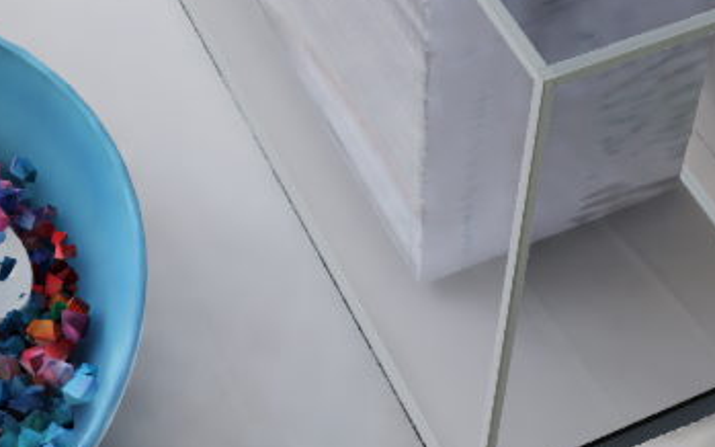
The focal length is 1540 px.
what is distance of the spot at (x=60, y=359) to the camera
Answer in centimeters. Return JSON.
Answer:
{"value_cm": 33.5}
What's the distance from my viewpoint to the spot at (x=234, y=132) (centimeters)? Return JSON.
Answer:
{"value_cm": 43.0}
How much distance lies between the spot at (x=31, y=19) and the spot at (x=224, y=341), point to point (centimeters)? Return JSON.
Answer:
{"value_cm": 13.0}
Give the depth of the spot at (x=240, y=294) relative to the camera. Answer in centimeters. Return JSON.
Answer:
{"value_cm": 39.7}
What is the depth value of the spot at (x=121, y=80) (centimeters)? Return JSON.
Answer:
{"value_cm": 44.2}
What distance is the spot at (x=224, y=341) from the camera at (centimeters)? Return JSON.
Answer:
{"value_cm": 38.8}
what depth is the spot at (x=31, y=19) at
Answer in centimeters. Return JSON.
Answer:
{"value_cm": 45.6}
